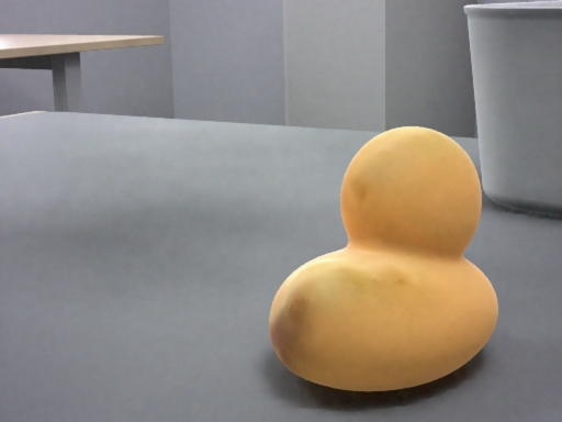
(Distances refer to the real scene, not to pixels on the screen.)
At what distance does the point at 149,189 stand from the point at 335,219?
12.4 cm

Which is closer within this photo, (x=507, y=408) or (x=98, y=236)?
(x=507, y=408)

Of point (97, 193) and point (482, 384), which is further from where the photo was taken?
point (97, 193)

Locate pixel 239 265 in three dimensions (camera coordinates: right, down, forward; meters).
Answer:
(-0.016, 0.021, 0.385)

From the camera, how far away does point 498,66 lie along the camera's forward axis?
445 mm

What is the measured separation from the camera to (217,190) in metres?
0.527

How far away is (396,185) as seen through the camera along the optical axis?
263 mm

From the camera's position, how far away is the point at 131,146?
68.2 centimetres

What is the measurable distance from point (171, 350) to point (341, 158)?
33.5 cm

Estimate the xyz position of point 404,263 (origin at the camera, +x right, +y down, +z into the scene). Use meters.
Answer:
(0.032, 0.014, 0.261)

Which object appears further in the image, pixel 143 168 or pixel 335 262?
pixel 143 168

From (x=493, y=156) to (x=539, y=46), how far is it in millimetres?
59

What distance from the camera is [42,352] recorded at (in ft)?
0.973

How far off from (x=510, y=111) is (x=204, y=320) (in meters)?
0.195

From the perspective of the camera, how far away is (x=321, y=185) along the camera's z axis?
0.536 metres

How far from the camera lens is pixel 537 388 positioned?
0.262 metres

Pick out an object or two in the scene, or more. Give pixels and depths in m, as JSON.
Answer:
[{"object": "yellow rubber duck", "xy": [397, 188], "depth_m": 0.263}]

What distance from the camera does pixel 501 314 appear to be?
32.1 centimetres
